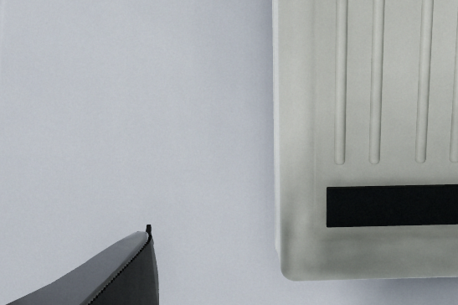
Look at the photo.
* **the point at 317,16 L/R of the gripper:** left
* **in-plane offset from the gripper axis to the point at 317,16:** left by 0.010 m; up by 0.036 m
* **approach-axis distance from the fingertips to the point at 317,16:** 0.033 m
